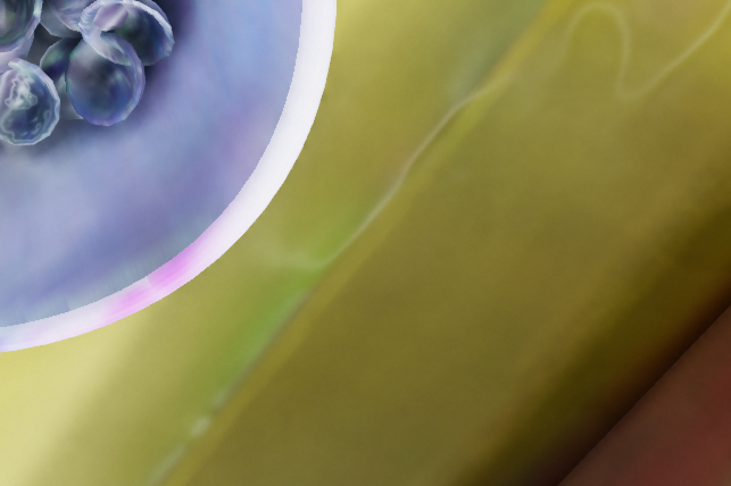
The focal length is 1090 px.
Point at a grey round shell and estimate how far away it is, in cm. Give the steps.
Position in the image: (21, 110)
Endpoints: (4, 72), (34, 144)
Size in pixels = √((34 − 4)² + (144 − 72)²) = 78 px
Real size ≈ 1.4 cm
Distance from the camera = focal length × real size ÷ size in pixels = 1090 × 1.4 ÷ 78 = 19.6 cm
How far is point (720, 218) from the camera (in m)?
0.218
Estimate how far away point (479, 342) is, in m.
0.229
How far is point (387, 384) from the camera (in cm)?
23.3
